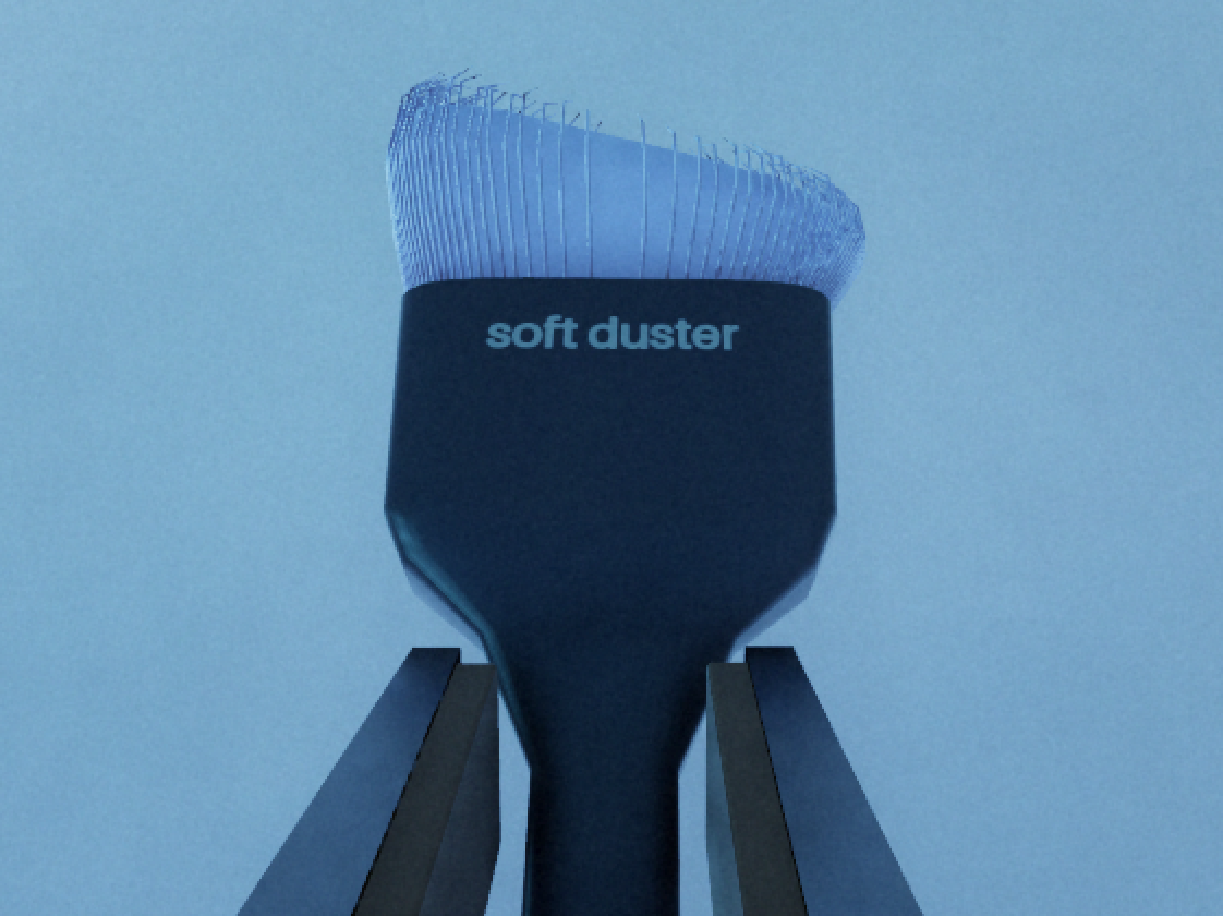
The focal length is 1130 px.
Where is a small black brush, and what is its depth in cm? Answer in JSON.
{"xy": [570, 461], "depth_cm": 10.1}
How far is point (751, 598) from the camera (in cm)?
9.6
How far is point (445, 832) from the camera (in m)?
0.063
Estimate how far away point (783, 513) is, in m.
0.099
